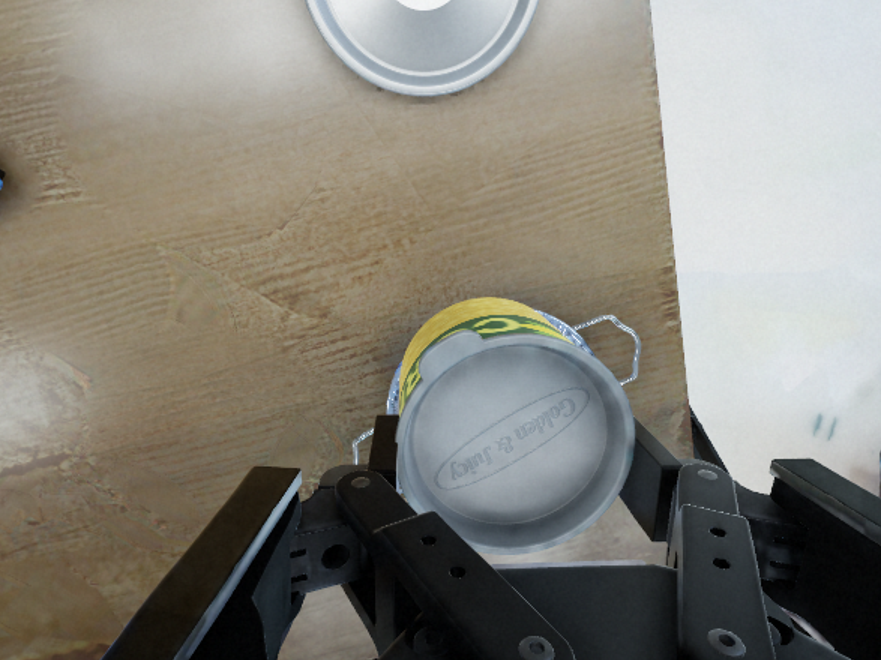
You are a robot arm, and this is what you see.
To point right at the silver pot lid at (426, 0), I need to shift 20 millimetres left and 148 millimetres up.
